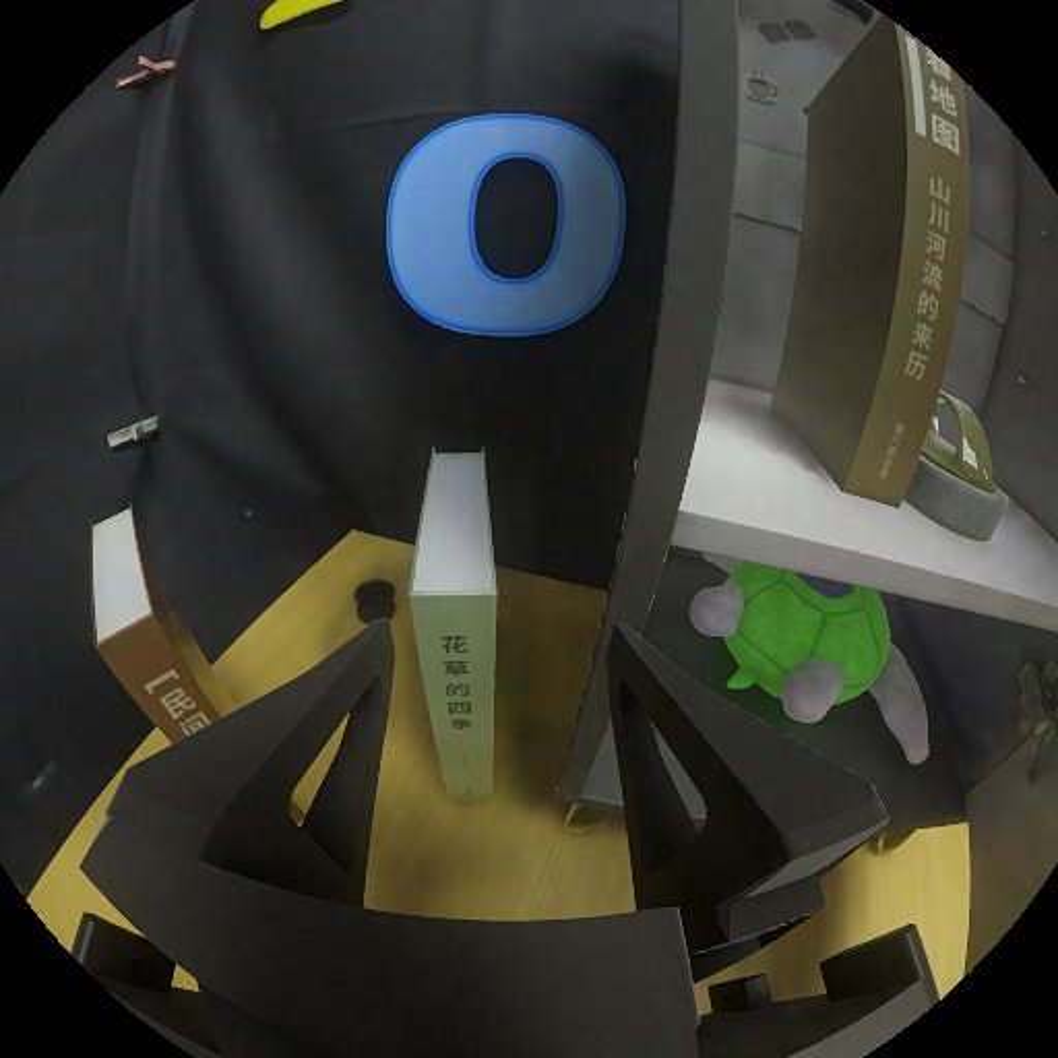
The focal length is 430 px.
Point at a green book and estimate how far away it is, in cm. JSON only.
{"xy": [447, 660], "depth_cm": 21.9}
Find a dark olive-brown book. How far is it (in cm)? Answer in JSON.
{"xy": [895, 246], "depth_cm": 11.0}
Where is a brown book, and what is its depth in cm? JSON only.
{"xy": [129, 639], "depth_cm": 14.8}
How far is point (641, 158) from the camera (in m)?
0.37
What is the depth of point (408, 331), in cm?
55.6
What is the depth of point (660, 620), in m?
0.38
